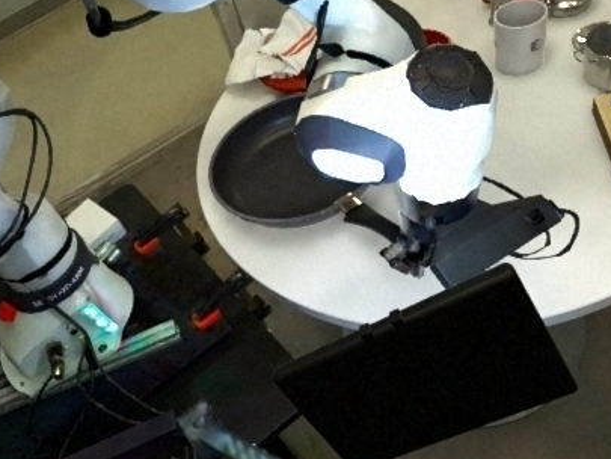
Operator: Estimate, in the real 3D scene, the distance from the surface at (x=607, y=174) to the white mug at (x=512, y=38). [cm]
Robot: 28.4 centimetres.
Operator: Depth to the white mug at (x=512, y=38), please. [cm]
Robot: 106.1 centimetres.
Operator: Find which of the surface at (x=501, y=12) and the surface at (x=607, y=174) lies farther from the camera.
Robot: The surface at (x=501, y=12).
